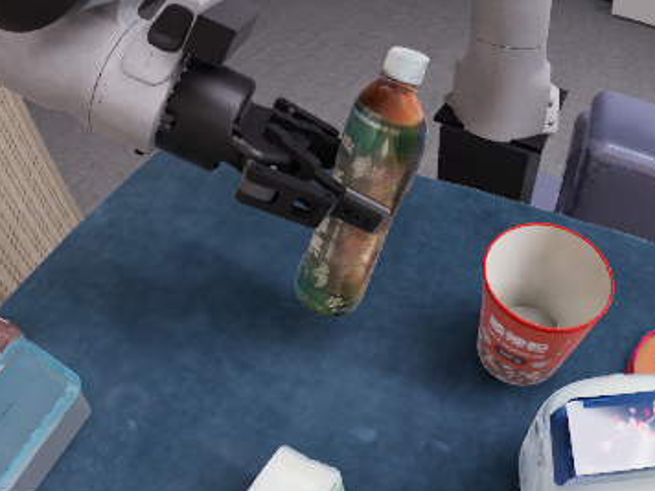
Query: What distance separates the tea bottle near column 339, row 267 from the camera, in cm? Round it.
Result: about 37 centimeters
Query: Please determine how far apart the red instant noodle bucket near column 543, row 263 and the tea bottle near column 339, row 267 are. [cm] Round it.
Result: about 20 centimeters
Query: Distance of the red instant noodle bucket near column 543, row 263 from the lens, in cm? Round it.
Result: about 42 centimeters
Query: How much distance separates the camera from the point at column 363, row 125, in cm? Round it.
Result: about 31 centimeters
Query: From where this photo was taken, how far away is the point at column 251, row 146, in cm? Round it.
Result: about 31 centimeters
Query: What's the depth to the point at column 206, row 6, in cm? Round it.
Result: about 27 centimeters
